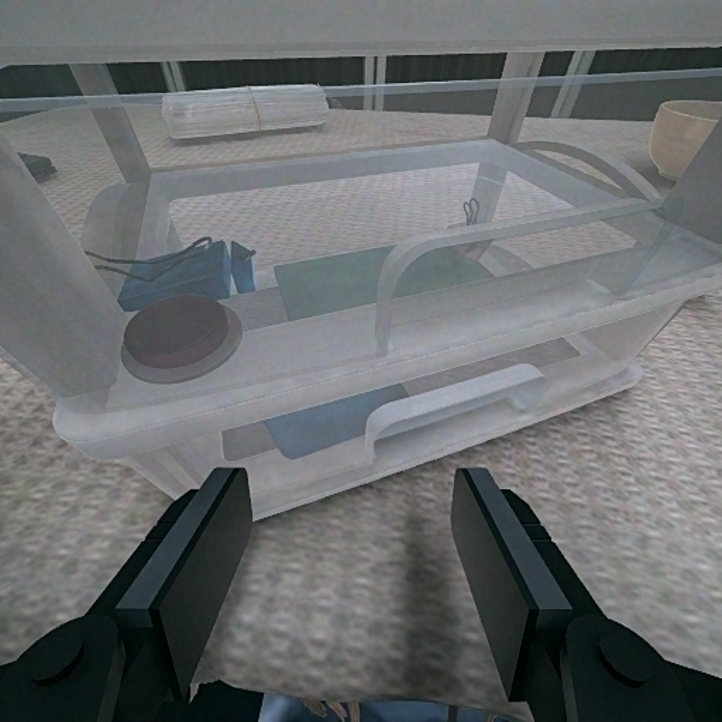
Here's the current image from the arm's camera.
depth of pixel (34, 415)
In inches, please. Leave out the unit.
5.8

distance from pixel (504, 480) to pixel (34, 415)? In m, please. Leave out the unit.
0.207

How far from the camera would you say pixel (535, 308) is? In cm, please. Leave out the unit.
8.9

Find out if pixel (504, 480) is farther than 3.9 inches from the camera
Yes.

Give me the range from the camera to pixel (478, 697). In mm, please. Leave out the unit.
90

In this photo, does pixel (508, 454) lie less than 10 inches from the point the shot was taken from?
Yes.

